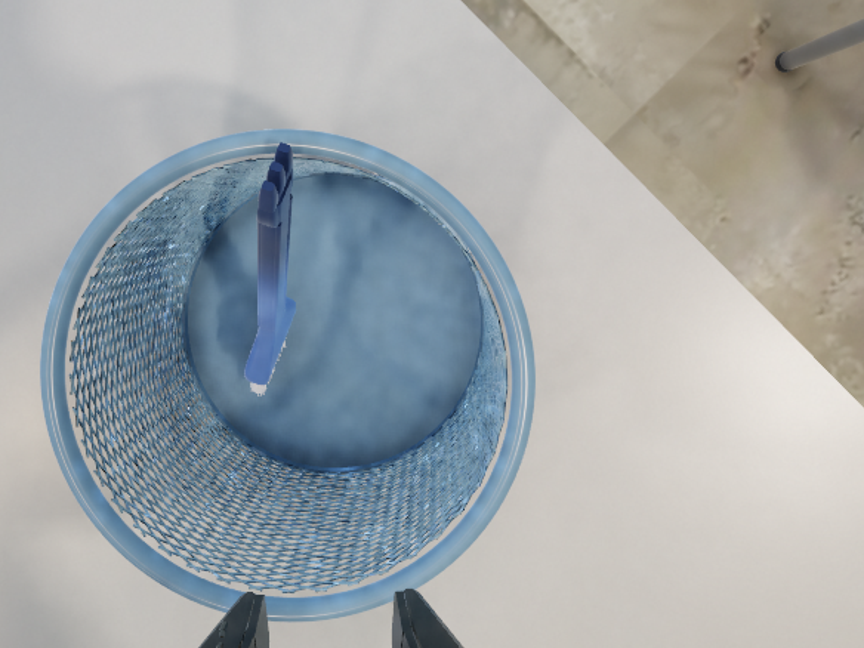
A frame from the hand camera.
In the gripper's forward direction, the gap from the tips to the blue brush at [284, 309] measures 106 mm.
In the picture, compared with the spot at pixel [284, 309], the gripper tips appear lower.
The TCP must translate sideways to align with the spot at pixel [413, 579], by 15 mm to the right.
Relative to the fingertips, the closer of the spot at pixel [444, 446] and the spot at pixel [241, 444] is the spot at pixel [444, 446].
